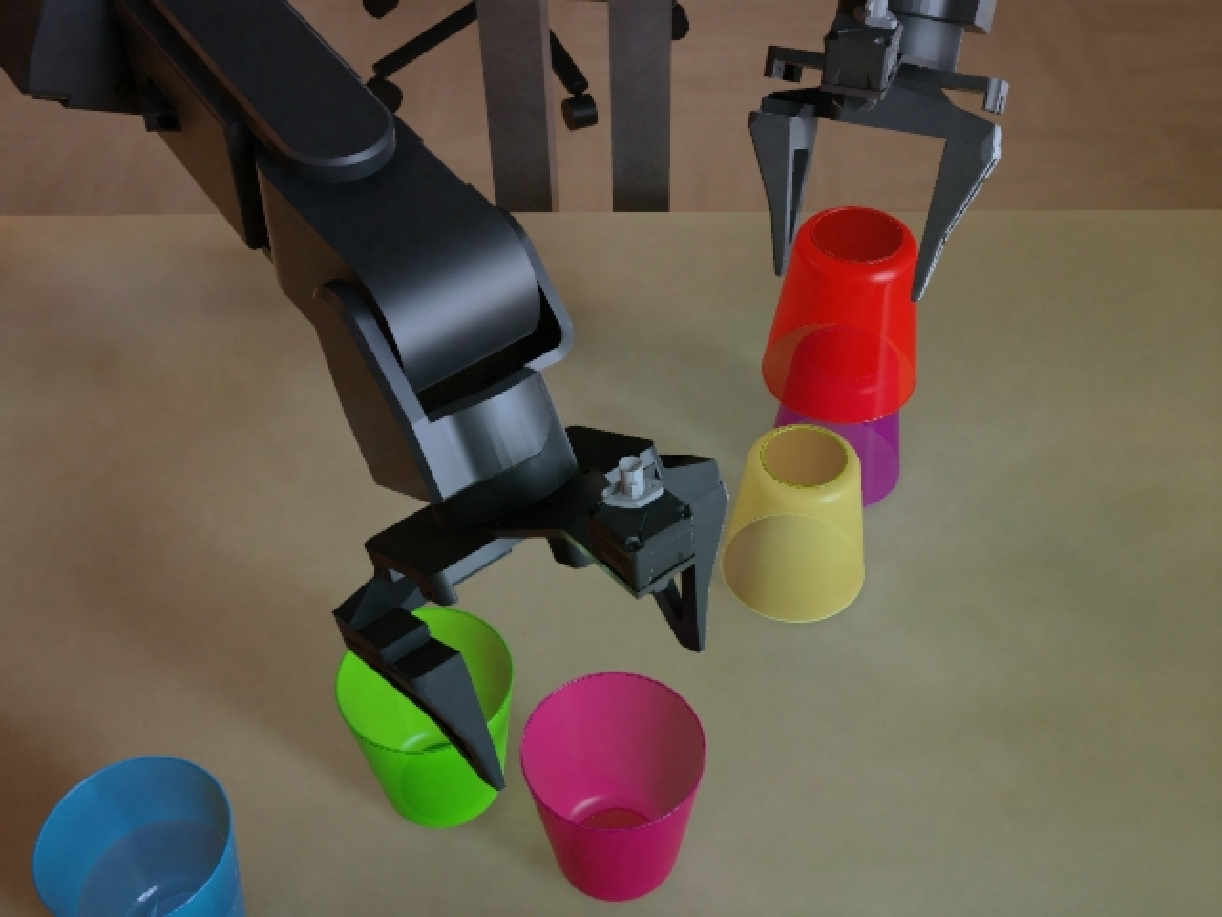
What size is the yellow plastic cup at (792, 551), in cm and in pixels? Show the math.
True size ~ 10.4 cm
Edge pixels: (792, 424), (792, 622)
Size in pixels = 622 - 424 = 198 px
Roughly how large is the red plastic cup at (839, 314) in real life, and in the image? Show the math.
True size ~ 10.3 cm
Edge pixels: (838, 423), (841, 206)
Size in pixels = sqrt((841 - 838)**2 + (423 - 206)**2) = 217 px
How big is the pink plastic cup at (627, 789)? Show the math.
True size ~ 9.7 cm
Edge pixels: (583, 676), (663, 882)
Size in pixels = sqrt((663 - 583)**2 + (882 - 676)**2) = 221 px
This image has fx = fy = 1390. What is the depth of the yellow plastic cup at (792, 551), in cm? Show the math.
Distance from the camera = focal length * true size / size in pixels = 1390 * 10.4 / 198 = 73.0 cm
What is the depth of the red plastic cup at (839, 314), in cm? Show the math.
Distance from the camera = focal length * true size / size in pixels = 1390 * 10.3 / 217 = 66.0 cm
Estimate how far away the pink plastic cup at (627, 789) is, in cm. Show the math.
Distance from the camera = focal length * true size / size in pixels = 1390 * 9.7 / 221 = 61.0 cm
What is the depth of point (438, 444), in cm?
47.4
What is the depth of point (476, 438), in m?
0.478
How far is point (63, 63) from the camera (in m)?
0.563
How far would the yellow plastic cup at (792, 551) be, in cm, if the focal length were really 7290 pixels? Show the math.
Distance from the camera = focal length * true size / size in pixels = 7290 * 10.4 / 198 = 382.9 cm
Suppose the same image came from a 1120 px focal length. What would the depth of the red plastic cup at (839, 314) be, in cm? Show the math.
Distance from the camera = focal length * true size / size in pixels = 1120 * 10.3 / 217 = 53.2 cm
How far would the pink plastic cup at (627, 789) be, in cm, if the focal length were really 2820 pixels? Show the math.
Distance from the camera = focal length * true size / size in pixels = 2820 * 9.7 / 221 = 123.8 cm
